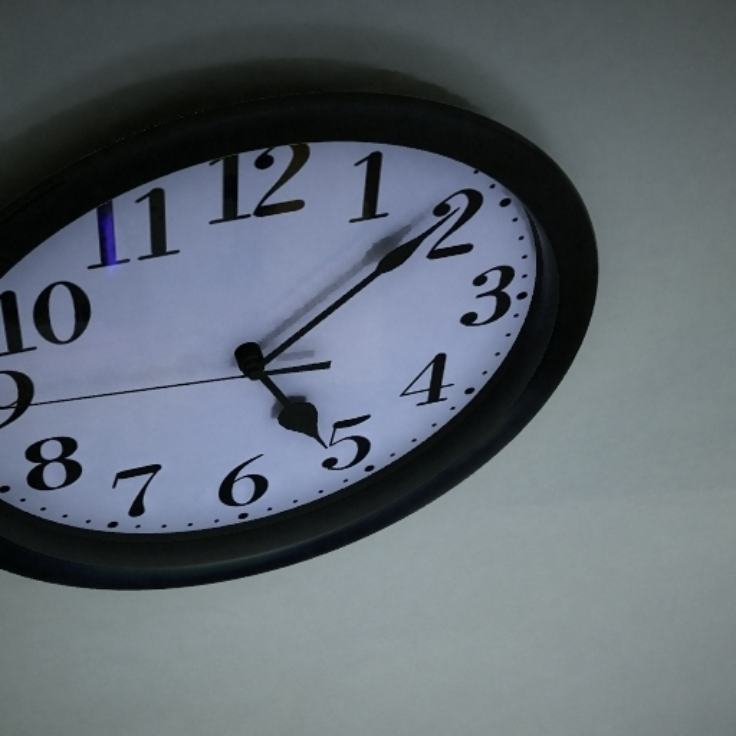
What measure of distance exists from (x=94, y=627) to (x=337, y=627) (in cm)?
12.4

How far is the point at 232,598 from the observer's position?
747 millimetres

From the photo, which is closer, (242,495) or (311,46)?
(311,46)

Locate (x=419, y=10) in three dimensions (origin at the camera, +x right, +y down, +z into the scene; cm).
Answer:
(1.6, -10.9, 51.7)

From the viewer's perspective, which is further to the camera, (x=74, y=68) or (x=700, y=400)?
(x=700, y=400)

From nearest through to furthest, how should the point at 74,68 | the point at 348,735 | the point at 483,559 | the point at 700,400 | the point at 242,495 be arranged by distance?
the point at 74,68
the point at 242,495
the point at 700,400
the point at 483,559
the point at 348,735

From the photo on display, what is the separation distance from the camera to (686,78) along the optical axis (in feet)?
1.898

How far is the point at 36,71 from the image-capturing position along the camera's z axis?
0.489 metres

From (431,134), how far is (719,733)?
2.128 ft

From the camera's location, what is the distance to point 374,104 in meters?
0.491

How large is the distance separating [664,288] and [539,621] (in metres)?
0.248

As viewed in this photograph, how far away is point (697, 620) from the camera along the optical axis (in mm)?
913

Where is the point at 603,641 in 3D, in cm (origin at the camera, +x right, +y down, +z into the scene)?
(12.4, 14.5, 89.7)

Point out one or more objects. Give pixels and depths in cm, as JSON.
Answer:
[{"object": "wall clock", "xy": [383, 311], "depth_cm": 59.1}]

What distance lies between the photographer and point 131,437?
0.602 meters

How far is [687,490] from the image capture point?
80.0 cm

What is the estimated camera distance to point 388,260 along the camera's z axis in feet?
1.823

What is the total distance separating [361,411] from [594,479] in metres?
0.171
